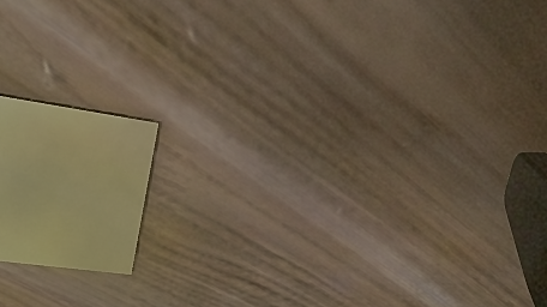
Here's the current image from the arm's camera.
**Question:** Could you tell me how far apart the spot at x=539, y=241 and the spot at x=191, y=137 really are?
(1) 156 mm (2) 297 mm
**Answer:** (1) 156 mm

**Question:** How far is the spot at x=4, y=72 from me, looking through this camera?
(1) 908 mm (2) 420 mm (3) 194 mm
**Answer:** (3) 194 mm

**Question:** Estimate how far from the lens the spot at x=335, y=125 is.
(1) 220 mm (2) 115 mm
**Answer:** (1) 220 mm

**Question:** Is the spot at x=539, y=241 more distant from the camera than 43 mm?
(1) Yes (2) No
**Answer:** (1) Yes

